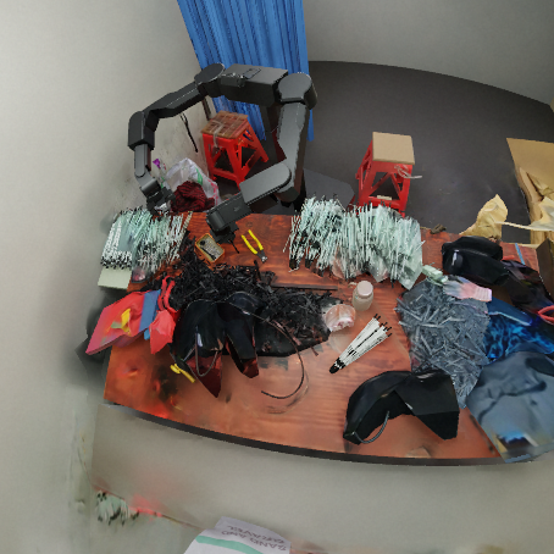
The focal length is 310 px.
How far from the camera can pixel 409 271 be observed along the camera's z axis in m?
1.069

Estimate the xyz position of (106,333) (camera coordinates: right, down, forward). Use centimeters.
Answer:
(-72.0, 22.0, 117.3)

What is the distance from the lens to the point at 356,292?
994 millimetres

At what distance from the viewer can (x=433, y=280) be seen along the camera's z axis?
1.059 metres

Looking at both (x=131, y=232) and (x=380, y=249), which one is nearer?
(x=380, y=249)

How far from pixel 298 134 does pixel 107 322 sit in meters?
1.046

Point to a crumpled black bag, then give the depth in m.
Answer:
(238, 312), 1.030 m

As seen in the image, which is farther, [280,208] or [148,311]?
[280,208]

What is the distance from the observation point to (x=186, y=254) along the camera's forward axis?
1.314 metres

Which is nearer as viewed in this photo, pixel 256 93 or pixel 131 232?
pixel 256 93

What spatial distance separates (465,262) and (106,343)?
1.435 metres

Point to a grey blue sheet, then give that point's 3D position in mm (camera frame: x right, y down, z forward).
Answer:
(511, 400), at (805, 424, 805)

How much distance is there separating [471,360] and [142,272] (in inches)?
54.21

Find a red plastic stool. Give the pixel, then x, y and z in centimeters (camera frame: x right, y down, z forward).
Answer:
(222, 132), at (-39.3, -98.7, 198.4)

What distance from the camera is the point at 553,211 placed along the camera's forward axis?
46.87 inches

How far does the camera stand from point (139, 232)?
136.7cm

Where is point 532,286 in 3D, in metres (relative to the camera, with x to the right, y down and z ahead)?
(0.994, 0.017, 0.937)

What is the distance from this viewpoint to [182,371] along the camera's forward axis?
111.0 cm

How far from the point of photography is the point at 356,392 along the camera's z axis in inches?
38.25

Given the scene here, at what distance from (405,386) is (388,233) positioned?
22.46 inches
